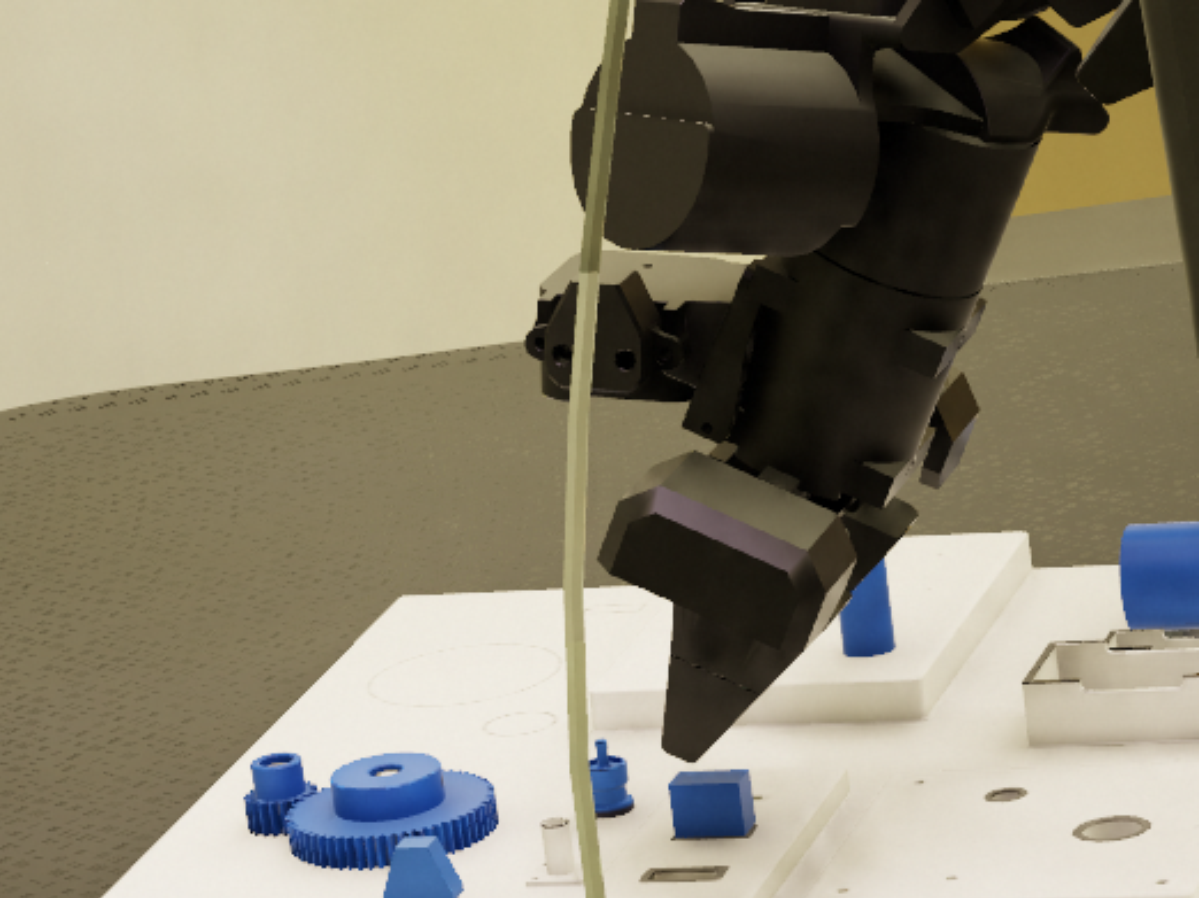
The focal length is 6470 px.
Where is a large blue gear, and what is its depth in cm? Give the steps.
Location: (352, 837)
Endpoints: (287, 832), (493, 786)
Apparent span = sqrt((493 - 287)^2 + (832 - 786)^2) = 211 px
True span ≈ 6.3 cm
Depth = focal length * true span / apparent span = 6470 * 6.3 / 211 = 193.2 cm
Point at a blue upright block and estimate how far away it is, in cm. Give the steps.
Location: (428, 871)
Endpoints: (385, 884), (463, 884)
Apparent span = 463 - 385 = 78 px
True span ≈ 2.2 cm
Depth = focal length * true span / apparent span = 6470 * 2.2 / 78 = 182.5 cm
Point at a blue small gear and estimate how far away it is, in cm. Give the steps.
Location: (281, 779)
Endpoints: (272, 833), (288, 753)
Apparent span = sqrt((288 - 272)^2 + (833 - 753)^2) = 82 px
True span ≈ 2.6 cm
Depth = focal length * true span / apparent span = 6470 * 2.6 / 82 = 205.1 cm
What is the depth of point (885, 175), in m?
1.747
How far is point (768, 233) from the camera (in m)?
1.718
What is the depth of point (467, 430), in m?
2.383
